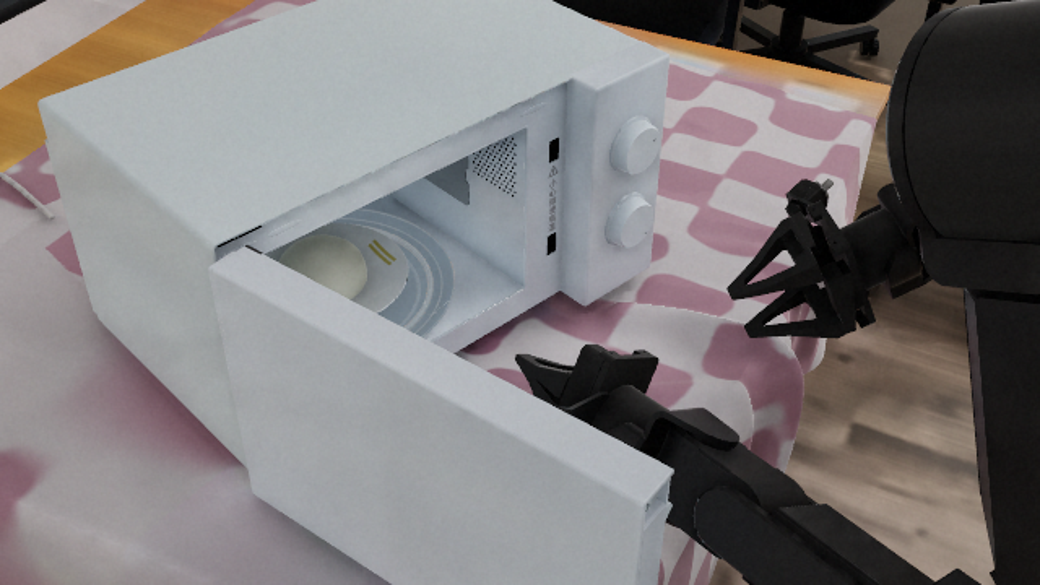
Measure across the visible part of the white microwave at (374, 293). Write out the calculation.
True size: about 48.1 cm
Edges: (89, 297), (609, 291)
Size in the image = sqrt((609 - 89)^2 + (297 - 291)^2) = 520 px
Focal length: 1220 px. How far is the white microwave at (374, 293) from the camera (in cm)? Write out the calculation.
Distance from the camera = focal length * true size / size in the image = 1220 * 48.1 / 520 = 112.8 cm
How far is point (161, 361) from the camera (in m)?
1.06
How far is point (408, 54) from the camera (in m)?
1.07
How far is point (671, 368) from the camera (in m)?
1.13
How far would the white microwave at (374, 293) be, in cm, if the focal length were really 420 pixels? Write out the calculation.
Distance from the camera = focal length * true size / size in the image = 420 * 48.1 / 520 = 38.9 cm
